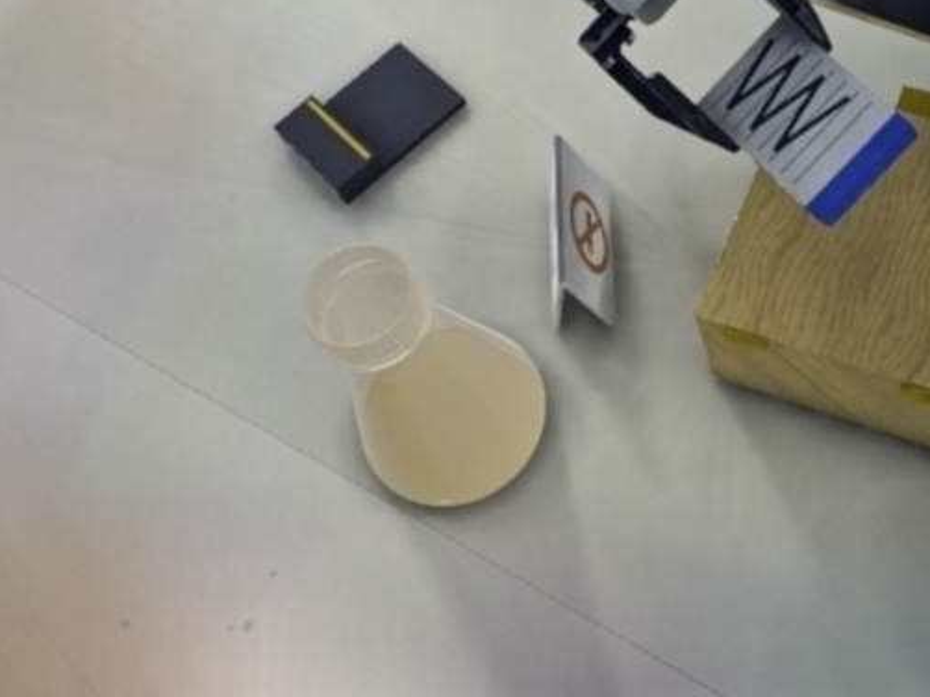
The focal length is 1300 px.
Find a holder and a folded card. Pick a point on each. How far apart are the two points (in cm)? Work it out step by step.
Holder: at (321, 136), depth ~ 80.3 cm
Folded card: at (584, 195), depth ~ 73.5 cm
Offset in the image plane ~ 17.1 cm
Depth offset = 80.3 - 73.5 = 6.8 cm
Distance = sqrt(offset in the image plane**2 + depth offset**2) = sqrt(17.1**2 + 6.8**2) = 18.4 cm
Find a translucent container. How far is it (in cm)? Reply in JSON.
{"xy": [484, 416], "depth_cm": 65.3}
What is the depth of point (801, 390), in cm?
67.2
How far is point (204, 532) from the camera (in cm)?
71.3
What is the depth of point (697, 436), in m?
0.693
